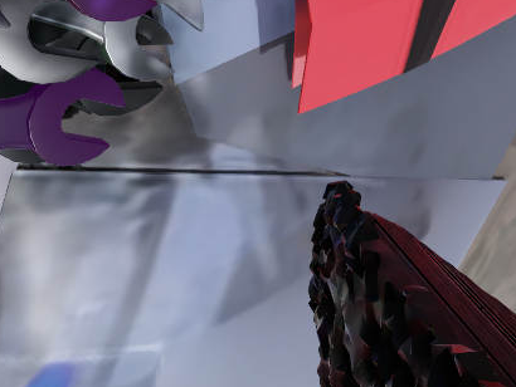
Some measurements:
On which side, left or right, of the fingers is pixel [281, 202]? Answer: right
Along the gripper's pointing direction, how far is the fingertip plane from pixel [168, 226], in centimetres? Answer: 10.9
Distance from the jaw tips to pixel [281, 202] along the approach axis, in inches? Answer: 5.1
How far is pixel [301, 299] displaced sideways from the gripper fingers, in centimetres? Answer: right: 4.4
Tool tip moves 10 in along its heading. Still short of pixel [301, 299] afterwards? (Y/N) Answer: N
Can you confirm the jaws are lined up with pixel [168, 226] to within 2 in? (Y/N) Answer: N
